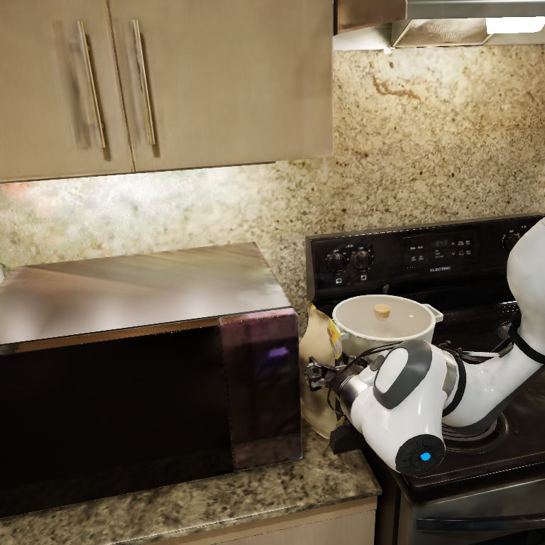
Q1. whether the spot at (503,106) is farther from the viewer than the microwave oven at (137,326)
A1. yes

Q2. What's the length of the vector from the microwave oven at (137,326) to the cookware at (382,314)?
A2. 0.598 m

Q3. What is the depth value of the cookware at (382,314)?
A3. 1.075 m

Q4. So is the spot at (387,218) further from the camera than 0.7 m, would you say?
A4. yes

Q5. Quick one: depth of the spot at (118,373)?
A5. 0.741 m

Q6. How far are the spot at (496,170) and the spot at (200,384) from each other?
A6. 1.096 m

